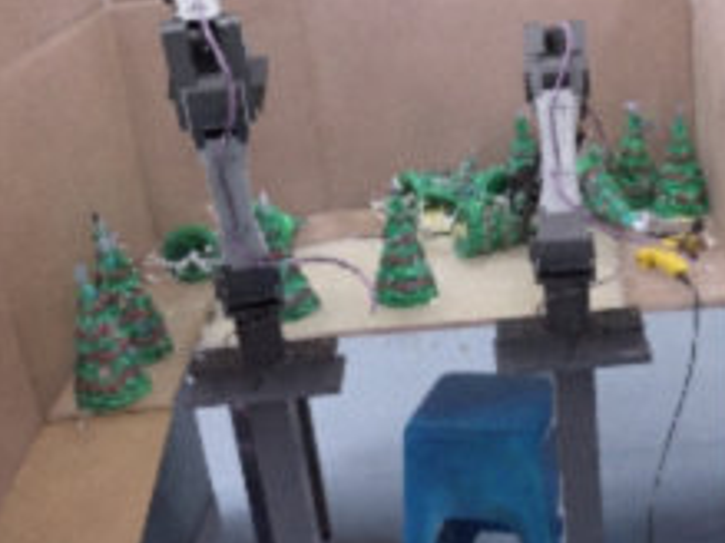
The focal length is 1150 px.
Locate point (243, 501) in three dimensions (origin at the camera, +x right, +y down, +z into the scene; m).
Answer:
(-0.276, 0.546, 2.719)

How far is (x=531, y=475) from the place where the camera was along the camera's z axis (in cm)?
190.3

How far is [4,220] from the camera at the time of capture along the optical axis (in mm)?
1550

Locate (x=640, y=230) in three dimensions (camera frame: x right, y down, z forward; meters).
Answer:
(0.489, -0.072, 1.977)

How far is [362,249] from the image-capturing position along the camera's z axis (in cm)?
208.9

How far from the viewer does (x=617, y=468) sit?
8.544 feet

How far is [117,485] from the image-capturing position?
4.562 feet

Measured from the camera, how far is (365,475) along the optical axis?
275.1 cm

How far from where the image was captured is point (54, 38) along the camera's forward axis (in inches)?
71.58

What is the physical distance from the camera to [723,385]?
291.4 cm

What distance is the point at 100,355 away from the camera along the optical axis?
1567mm

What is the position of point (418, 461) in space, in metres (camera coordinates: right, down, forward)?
(0.100, 0.332, 1.976)
